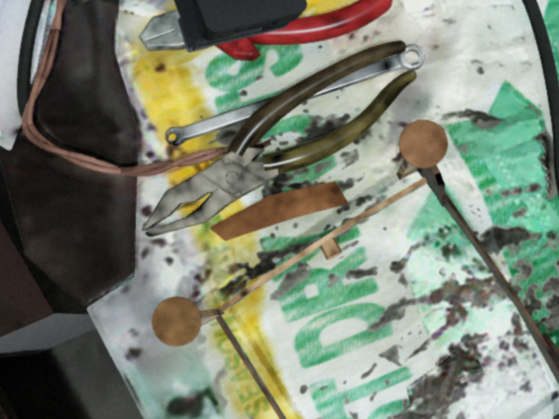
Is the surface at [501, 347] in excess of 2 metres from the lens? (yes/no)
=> No
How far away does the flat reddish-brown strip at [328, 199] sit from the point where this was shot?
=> About 0.827 metres
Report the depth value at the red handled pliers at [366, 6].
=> About 0.825 metres
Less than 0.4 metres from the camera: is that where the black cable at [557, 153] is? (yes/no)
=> No
